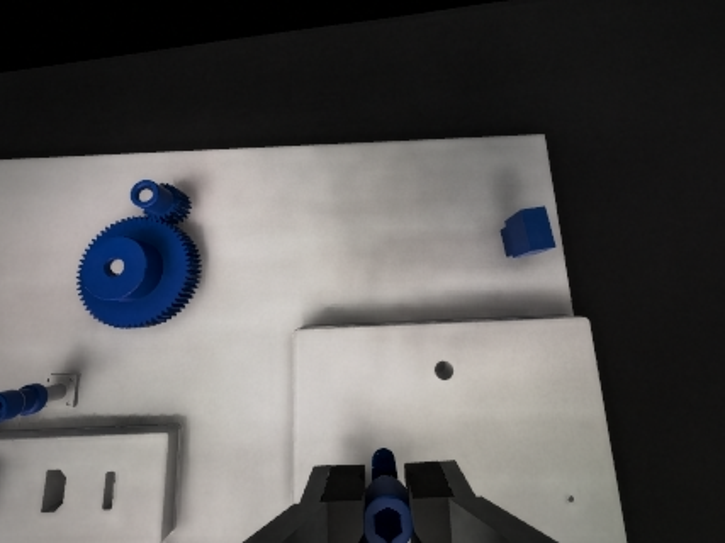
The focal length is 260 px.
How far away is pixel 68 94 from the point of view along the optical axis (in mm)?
183

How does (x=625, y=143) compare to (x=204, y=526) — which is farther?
(x=625, y=143)

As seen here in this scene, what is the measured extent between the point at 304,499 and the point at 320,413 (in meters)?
0.068

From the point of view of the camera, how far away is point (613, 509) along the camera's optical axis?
113 millimetres

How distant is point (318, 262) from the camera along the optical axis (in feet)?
0.494

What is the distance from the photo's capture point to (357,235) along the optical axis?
0.152 metres

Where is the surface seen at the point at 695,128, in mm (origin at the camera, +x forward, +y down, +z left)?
(159, -93, -216)

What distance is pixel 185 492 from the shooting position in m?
0.136

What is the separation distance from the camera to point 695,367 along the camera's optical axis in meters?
0.138

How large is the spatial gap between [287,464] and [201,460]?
0.046 meters

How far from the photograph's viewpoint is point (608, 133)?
0.528ft

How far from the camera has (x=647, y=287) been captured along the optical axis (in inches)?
5.73

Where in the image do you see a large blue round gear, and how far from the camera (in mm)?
(148, 243), 145 mm

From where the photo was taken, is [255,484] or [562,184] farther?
[562,184]

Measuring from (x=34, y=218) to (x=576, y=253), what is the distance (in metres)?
0.329

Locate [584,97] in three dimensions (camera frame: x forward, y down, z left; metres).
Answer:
(0.166, -0.116, -0.148)

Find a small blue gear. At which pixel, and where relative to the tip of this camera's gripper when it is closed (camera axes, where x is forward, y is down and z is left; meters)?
(174, 207), offset (0.074, -0.100, 0.113)

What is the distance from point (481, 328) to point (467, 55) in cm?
18.4
